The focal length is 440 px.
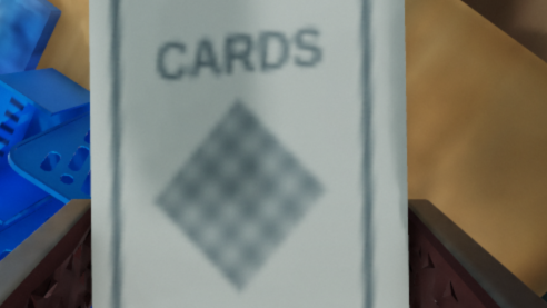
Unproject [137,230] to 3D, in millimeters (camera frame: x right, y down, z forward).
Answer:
(-26, 14, 81)

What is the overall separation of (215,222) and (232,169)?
0.035 feet

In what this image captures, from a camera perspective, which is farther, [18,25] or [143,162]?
[18,25]

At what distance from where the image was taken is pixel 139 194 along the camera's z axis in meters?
0.081

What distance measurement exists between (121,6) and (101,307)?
0.057 m

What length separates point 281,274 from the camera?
8.2 cm

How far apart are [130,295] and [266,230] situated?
28mm

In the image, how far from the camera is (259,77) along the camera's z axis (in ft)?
0.268

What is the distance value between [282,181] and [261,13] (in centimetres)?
3.2

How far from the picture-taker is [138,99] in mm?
81

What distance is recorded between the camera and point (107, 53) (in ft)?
0.266

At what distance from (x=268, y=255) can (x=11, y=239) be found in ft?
0.766

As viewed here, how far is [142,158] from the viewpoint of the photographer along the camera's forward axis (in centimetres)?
8.1

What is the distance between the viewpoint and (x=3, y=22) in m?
0.270

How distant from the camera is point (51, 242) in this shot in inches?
2.84

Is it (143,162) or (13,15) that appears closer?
(143,162)

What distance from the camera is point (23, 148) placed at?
0.702 ft

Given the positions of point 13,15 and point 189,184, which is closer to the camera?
point 189,184

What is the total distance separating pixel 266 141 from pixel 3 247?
0.759ft

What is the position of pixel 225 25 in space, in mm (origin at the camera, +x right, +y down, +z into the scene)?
(-9, -24, 81)

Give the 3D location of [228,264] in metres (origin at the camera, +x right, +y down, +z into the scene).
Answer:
(-0.008, 0.021, 0.081)
